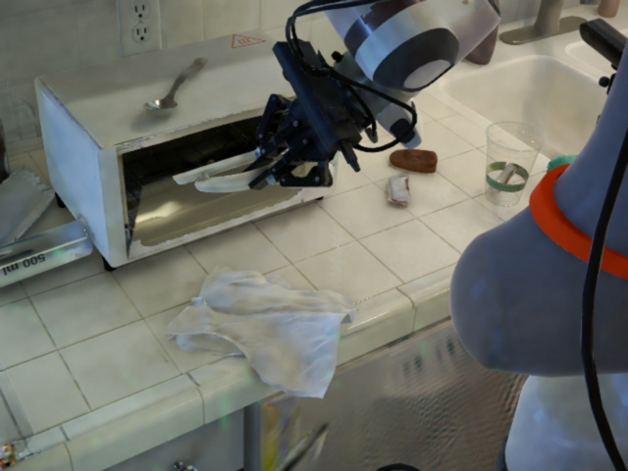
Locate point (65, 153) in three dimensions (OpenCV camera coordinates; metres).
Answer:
(-0.333, -0.110, 1.109)

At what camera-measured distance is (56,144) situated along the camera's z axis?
113.3 cm

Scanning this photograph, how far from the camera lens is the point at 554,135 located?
5.877 feet

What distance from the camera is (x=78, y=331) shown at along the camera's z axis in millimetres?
1025

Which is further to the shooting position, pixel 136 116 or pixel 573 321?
pixel 136 116

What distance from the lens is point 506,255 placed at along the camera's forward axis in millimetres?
543

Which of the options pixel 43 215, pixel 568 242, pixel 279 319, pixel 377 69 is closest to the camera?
pixel 568 242

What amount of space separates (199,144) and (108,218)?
31.1 cm

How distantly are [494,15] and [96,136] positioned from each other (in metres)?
0.492

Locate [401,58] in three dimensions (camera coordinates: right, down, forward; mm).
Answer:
(82, -164, 770)

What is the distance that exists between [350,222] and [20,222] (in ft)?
1.554

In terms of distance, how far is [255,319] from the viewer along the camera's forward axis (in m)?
1.006

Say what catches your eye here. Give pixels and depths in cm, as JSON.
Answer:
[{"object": "clear plastic cup", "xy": [514, 138], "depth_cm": 128.9}, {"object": "silver can", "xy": [51, 248], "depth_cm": 108.7}, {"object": "silver metal spoon", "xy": [161, 105], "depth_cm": 107.5}, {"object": "crumpled white towel", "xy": [260, 305], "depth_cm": 103.4}]

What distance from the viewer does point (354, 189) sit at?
4.293ft

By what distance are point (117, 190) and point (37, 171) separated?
339mm

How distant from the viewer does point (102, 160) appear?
0.996 m

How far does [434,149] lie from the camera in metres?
1.420

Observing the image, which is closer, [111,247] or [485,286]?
[485,286]
